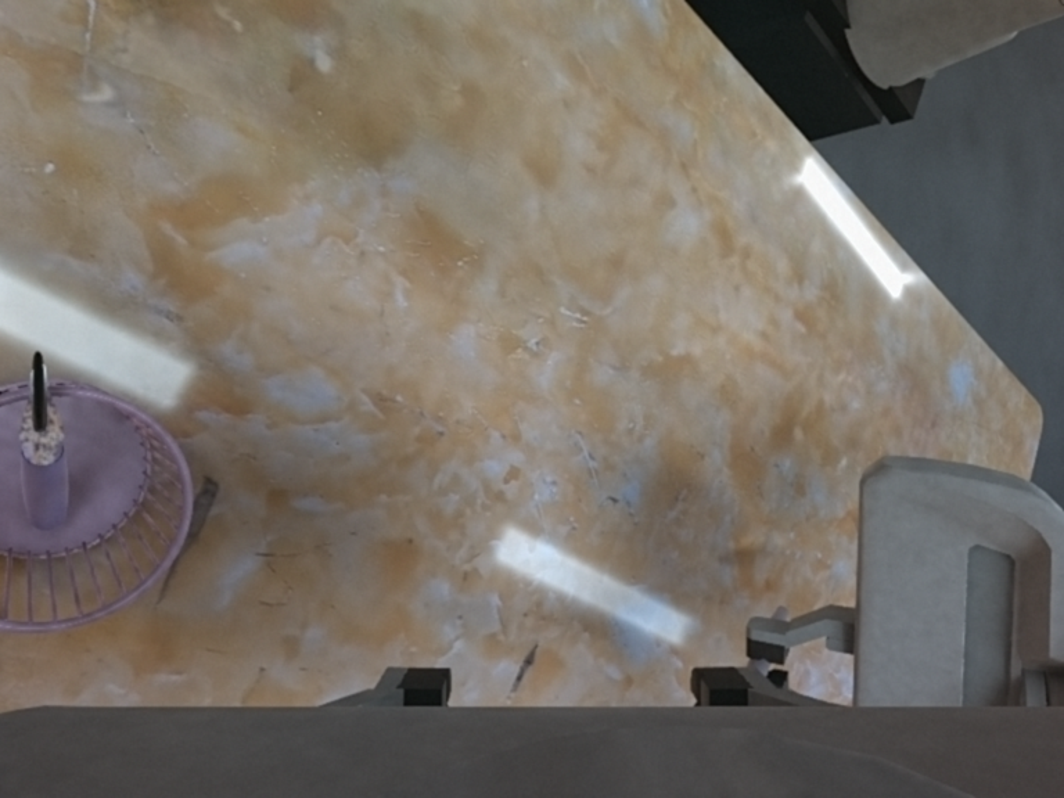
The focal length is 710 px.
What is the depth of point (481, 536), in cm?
43.8
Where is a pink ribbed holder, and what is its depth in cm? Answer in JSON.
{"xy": [108, 423], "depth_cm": 31.7}
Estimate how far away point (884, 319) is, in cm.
69.3
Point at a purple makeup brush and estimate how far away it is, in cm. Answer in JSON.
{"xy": [43, 481], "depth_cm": 24.7}
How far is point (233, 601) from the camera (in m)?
0.355
